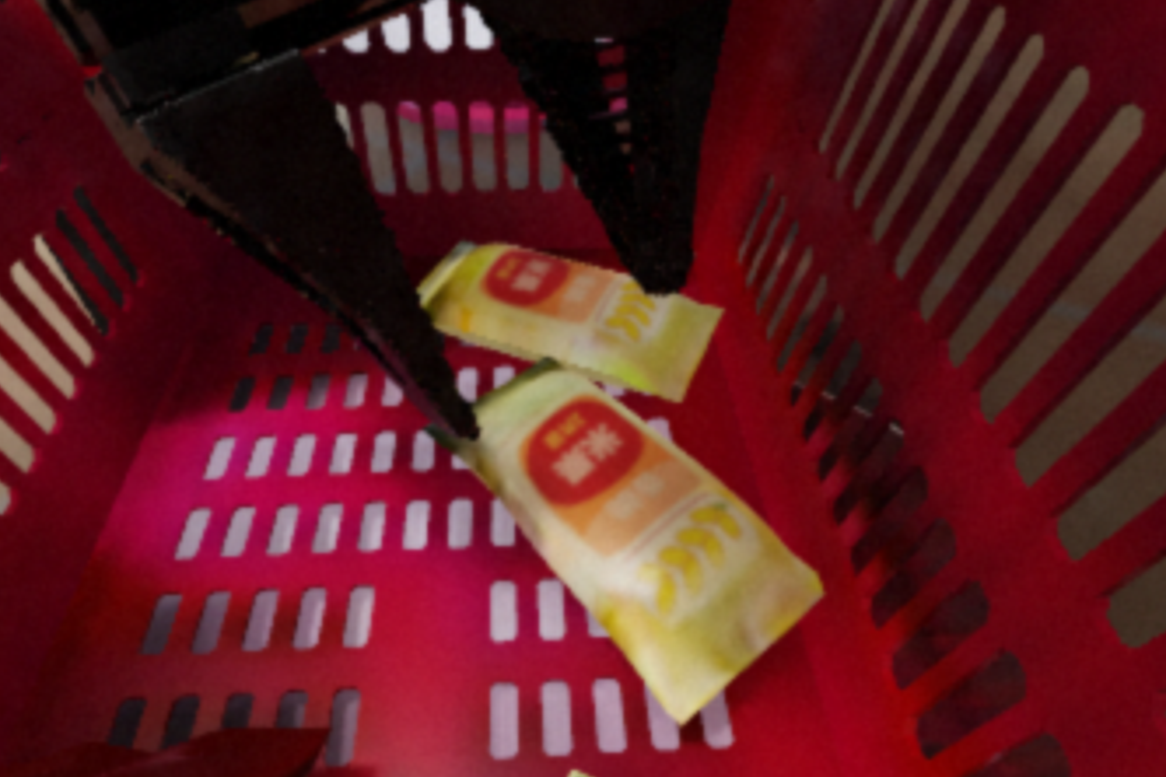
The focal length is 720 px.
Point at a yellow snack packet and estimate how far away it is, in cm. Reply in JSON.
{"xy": [723, 600], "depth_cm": 15.0}
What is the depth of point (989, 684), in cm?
16.8
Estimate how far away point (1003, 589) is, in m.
0.111
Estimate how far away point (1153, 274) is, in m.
0.091
